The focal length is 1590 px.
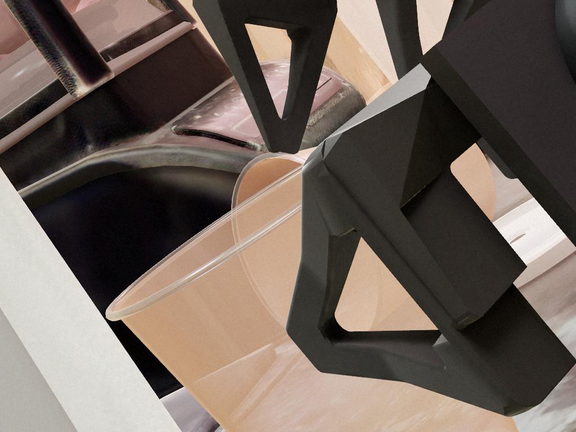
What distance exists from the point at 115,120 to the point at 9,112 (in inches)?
2.50

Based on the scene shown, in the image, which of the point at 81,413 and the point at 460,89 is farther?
the point at 81,413

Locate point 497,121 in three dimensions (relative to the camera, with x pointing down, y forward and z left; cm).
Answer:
(-1.8, 30.3, -4.0)

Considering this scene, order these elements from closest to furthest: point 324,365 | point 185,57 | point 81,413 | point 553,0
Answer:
point 553,0 → point 324,365 → point 81,413 → point 185,57

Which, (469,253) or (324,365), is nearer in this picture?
(469,253)

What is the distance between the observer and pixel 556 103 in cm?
31.3

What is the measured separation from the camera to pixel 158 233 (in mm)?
824

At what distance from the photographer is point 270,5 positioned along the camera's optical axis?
2.300 feet

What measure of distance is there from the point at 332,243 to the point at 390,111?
0.037 metres

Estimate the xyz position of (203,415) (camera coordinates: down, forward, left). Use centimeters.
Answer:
(8.9, 70.9, 3.7)

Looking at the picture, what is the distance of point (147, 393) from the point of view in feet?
1.754

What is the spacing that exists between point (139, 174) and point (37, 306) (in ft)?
0.988

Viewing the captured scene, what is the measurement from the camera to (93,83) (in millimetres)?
820

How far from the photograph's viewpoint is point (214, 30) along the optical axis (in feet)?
2.272

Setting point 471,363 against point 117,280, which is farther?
point 117,280

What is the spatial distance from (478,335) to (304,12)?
412mm

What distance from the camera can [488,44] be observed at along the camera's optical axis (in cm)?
31.0

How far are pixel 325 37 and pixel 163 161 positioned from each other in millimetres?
126

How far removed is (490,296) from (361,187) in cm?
3.4

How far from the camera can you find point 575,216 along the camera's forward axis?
0.994ft

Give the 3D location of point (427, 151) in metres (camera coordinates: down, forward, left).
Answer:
(-0.013, 0.316, -0.028)

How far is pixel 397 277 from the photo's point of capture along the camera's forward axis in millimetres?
317

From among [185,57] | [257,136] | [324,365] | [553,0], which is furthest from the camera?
[185,57]
